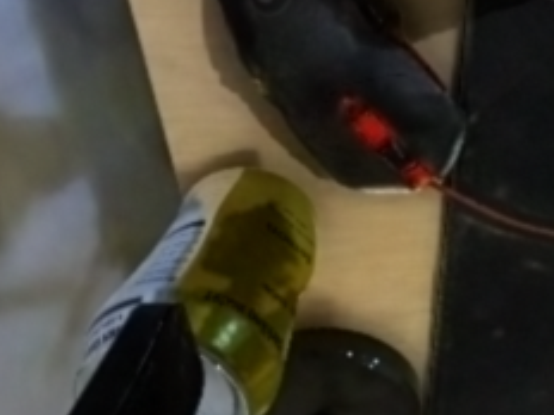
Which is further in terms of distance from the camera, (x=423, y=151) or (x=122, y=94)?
(x=122, y=94)

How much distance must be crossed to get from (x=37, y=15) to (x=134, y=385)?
73.6 cm

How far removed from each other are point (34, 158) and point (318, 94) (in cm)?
59.3

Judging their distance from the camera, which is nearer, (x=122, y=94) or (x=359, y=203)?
(x=359, y=203)

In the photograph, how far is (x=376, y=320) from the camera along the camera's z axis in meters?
0.307

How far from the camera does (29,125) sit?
0.711 m

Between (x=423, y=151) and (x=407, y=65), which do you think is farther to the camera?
(x=423, y=151)

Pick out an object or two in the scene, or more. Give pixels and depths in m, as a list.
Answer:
- black computer mouse (287, 29): 0.187 m
- black desk lamp (349, 394): 0.311 m

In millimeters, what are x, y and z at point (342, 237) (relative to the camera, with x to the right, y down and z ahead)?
(38, 15, 279)

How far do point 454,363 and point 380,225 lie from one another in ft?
0.350

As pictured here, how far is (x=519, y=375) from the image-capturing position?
11.97 inches

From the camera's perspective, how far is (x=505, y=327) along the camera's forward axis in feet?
0.935

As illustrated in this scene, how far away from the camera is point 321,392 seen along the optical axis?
0.314m

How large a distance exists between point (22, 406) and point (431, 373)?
1.793 ft

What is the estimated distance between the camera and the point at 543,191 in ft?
0.769

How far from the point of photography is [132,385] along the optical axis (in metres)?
0.080

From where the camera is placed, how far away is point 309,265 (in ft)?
0.734

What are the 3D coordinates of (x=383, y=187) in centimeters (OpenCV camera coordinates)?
(5.1, -0.9, 23.6)
